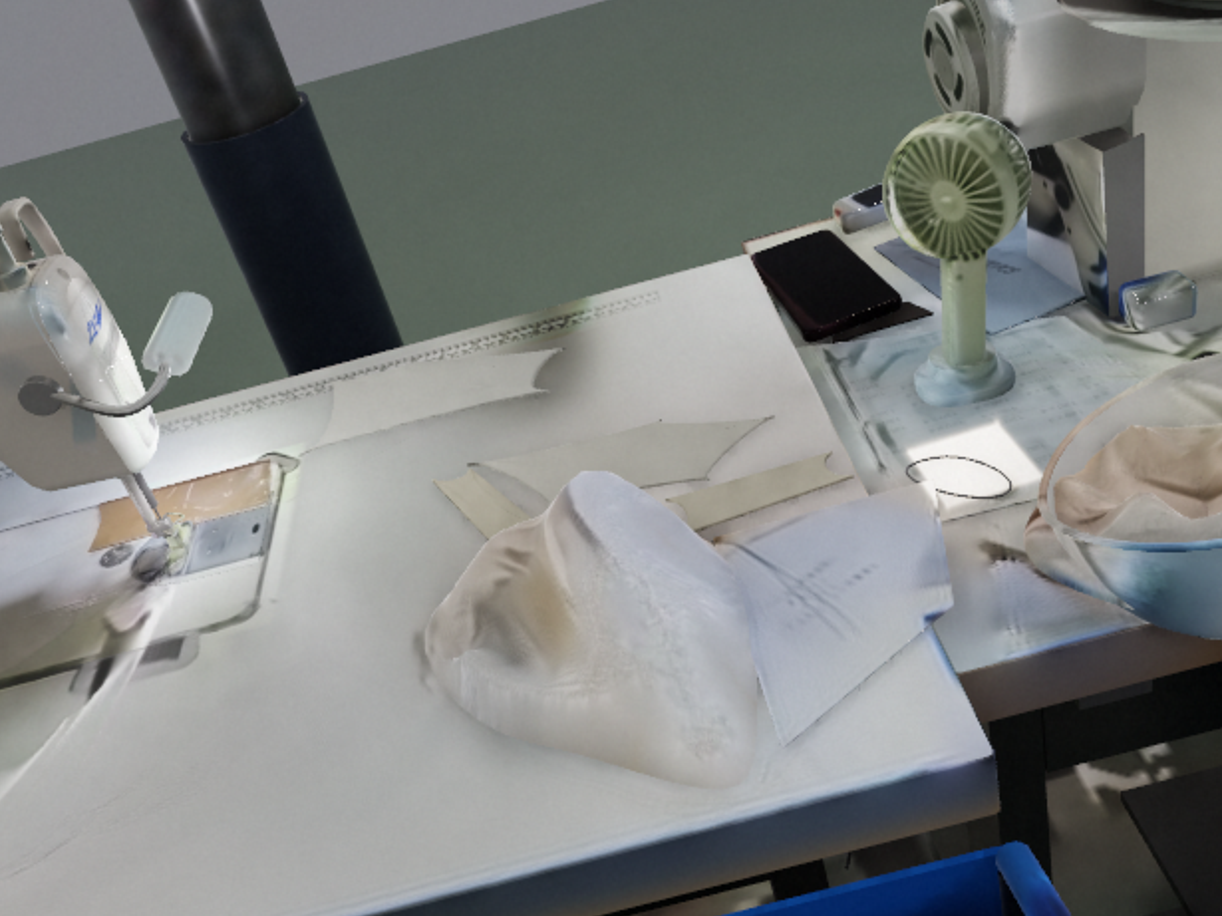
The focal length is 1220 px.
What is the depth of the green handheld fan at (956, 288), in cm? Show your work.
Real span ≈ 18.9 cm
Edges: (956, 111), (956, 407)
Apparent span = 407 - 111 = 296 px
Depth = focal length × real span / apparent span = 1220 × 18.9 / 296 = 77.9 cm
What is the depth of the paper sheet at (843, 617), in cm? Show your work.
Real span ≈ 10.7 cm
Edges: (751, 642), (951, 588)
Apparent span = √((951 - 751)² + (642 - 588)²) = 207 px
Depth = focal length × real span / apparent span = 1220 × 10.7 / 207 = 63.1 cm
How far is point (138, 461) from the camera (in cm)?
75.8
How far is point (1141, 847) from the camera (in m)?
1.334
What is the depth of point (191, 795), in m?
0.639
